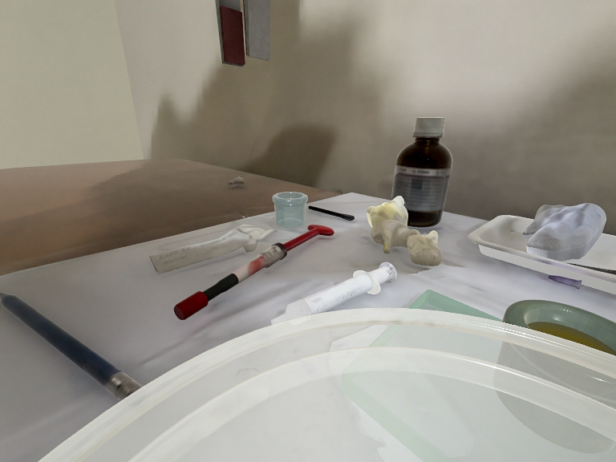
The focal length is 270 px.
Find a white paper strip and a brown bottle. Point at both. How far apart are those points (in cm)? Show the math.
White paper strip: at (229, 242), depth ≈ 22.7 cm
Brown bottle: at (426, 159), depth ≈ 25.2 cm
Gap in the image plane ≈ 19.0 cm
Depth gap = 25.2 - 22.7 = 2.5 cm
Straight-line distance = √(gap in the image plane² + depth gap²) = √(19.0² + 2.5²) = 19.2 cm
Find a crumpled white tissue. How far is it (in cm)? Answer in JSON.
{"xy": [570, 237], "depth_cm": 19.8}
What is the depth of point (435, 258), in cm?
19.6
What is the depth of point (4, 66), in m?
0.877
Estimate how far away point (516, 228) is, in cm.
27.0
